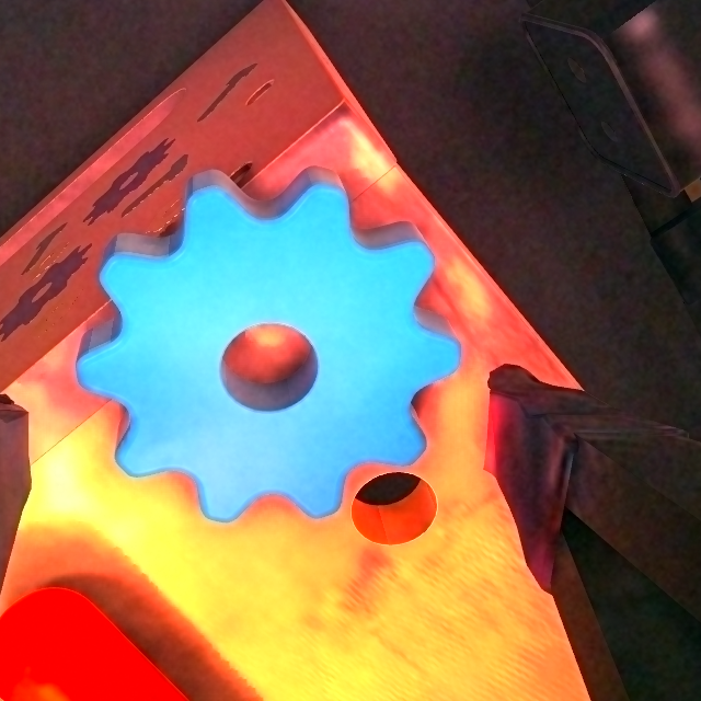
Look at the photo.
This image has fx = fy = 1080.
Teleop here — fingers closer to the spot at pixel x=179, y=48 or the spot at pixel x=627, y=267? The spot at pixel x=179, y=48 — that one's closer.
